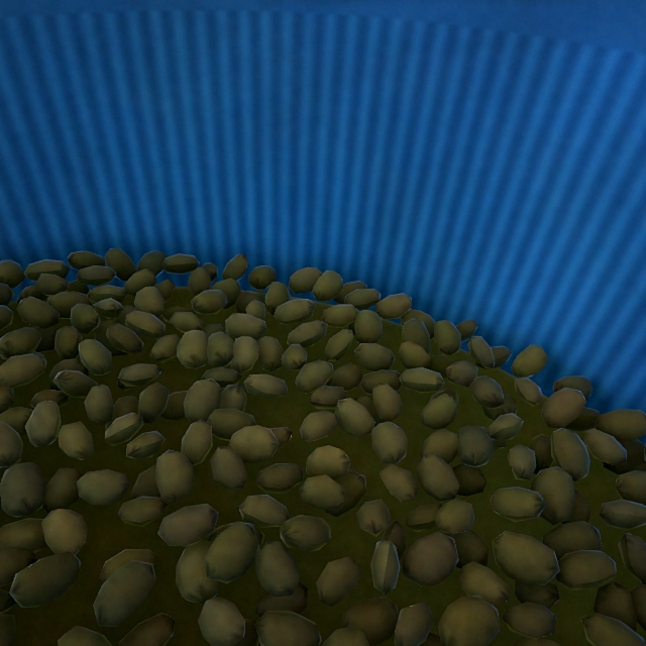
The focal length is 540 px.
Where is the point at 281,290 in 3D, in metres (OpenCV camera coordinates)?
(-0.015, -0.012, 0.189)

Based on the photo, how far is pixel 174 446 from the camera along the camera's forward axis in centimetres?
14.4

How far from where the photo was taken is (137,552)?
0.12 m

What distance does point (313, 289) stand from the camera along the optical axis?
0.623 ft

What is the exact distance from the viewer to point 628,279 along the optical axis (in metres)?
0.15

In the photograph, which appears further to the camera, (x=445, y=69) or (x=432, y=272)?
(x=432, y=272)

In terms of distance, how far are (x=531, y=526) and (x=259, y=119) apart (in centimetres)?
15.0

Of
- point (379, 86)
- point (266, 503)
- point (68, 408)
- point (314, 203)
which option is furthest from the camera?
point (314, 203)

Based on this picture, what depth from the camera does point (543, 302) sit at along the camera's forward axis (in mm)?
169

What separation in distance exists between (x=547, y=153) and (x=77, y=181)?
15.3 centimetres

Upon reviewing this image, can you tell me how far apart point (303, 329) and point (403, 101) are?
8.0 cm

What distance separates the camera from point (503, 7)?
15.3cm

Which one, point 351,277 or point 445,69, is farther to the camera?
point 351,277

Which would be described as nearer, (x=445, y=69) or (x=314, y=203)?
(x=445, y=69)

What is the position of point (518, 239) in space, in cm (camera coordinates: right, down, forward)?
(6.1, -2.6, 16.9)

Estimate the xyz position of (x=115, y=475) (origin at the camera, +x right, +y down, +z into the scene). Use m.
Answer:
(-0.048, 0.036, 0.126)

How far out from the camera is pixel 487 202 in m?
0.17

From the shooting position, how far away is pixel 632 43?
13.9 cm

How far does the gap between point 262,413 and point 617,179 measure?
11.8 centimetres

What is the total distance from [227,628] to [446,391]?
0.09m

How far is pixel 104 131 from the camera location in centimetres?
18.2

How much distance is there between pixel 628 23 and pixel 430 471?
125 millimetres

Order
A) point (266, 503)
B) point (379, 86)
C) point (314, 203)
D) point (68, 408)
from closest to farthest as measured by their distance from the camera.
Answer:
point (266, 503) < point (68, 408) < point (379, 86) < point (314, 203)
